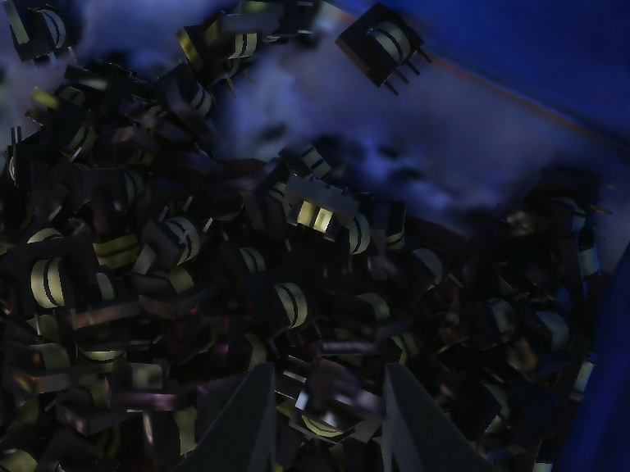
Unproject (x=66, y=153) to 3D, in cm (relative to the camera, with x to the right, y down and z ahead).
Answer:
(-6.1, -2.0, 17.8)

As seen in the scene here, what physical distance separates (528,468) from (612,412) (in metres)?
0.03

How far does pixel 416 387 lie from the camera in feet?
0.36

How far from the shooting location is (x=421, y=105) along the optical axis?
18.5 cm

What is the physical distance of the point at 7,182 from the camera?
18.2 centimetres

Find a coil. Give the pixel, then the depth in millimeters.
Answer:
[329,214], 149 millimeters

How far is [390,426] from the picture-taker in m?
0.11

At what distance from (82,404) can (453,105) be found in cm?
11.3

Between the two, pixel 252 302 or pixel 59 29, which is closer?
pixel 252 302

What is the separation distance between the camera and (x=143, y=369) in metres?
0.15

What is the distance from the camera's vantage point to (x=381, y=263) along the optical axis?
0.558 feet

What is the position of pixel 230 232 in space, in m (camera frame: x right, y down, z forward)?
(-0.021, -0.001, 0.179)

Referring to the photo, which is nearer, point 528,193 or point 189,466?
point 189,466

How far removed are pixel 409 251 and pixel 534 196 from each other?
0.03 metres

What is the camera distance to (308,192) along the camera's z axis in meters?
0.14

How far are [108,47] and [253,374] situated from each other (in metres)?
0.11

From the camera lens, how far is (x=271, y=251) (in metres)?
0.18

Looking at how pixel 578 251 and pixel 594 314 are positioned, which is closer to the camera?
pixel 578 251
